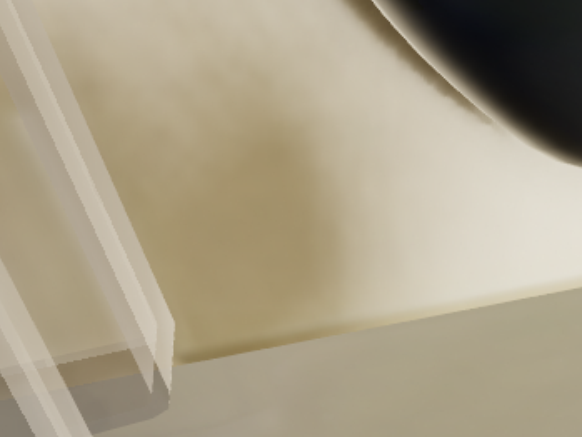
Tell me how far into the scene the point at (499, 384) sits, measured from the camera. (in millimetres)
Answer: Around 1283 millimetres.
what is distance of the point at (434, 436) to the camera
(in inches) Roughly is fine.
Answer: It's about 52 inches away.
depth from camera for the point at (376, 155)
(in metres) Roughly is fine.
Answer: Roughly 0.22 metres.
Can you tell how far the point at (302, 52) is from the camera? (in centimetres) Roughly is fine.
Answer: Somewhere near 21 centimetres.
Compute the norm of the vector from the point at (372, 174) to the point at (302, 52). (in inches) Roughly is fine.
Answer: Close to 1 inch.
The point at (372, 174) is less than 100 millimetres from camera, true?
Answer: no
